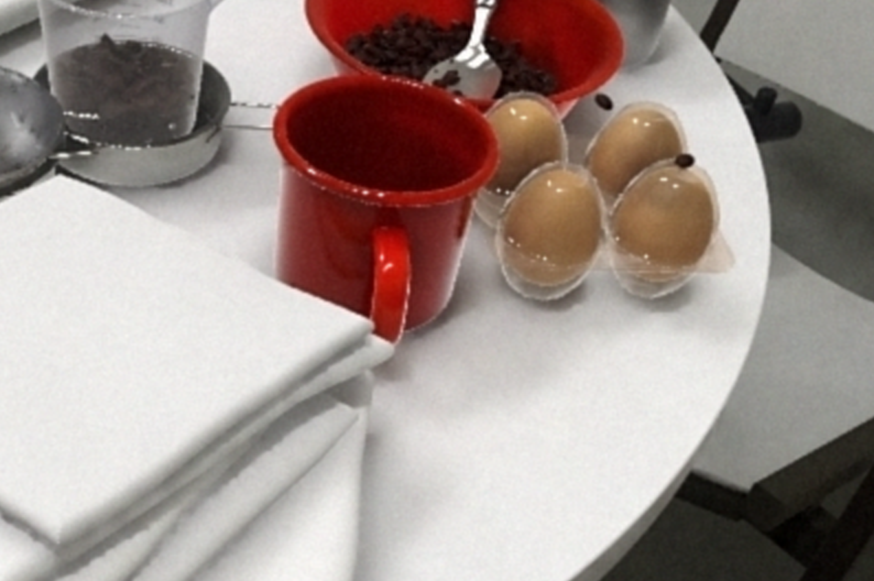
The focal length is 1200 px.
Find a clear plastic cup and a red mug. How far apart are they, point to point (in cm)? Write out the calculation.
Clear plastic cup: at (124, 1), depth ≈ 59.8 cm
Red mug: at (353, 207), depth ≈ 46.2 cm
Offset in the image plane ≈ 15.9 cm
Depth offset = 59.8 − 46.2 = 13.6 cm
Total distance = √(offset in the image plane² + depth offset²) = √(15.9² + 13.6²) = 20.9 cm
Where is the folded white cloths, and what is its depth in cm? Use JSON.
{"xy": [69, 348], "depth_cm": 38.3}
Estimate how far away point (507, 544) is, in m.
0.436
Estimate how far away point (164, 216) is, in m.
0.557
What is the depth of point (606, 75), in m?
0.584
